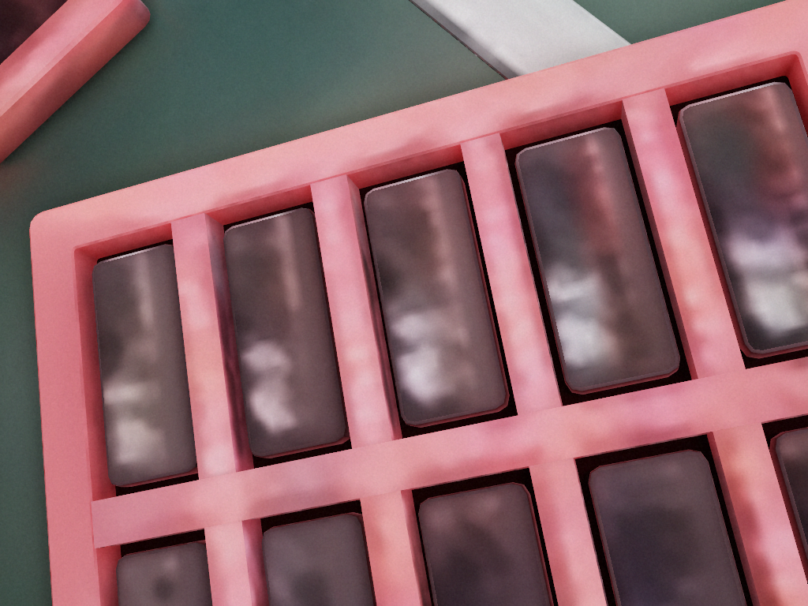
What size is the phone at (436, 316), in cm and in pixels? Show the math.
Physical size ≈ 11.3 cm
Endpoints: (407, 179), (458, 419)
Size in the image = sqrt((458 - 407)^2 + (419 - 179)^2) = 245 px
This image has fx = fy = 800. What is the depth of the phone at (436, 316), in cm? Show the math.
Distance = focal length * physical size / size in the image = 800 * 11.3 / 245 = 36.9 cm
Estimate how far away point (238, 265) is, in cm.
38.8
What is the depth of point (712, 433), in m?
0.32
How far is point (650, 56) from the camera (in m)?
0.35
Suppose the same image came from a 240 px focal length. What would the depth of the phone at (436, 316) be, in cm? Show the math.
Distance = focal length * physical size / size in the image = 240 * 11.3 / 245 = 11.1 cm
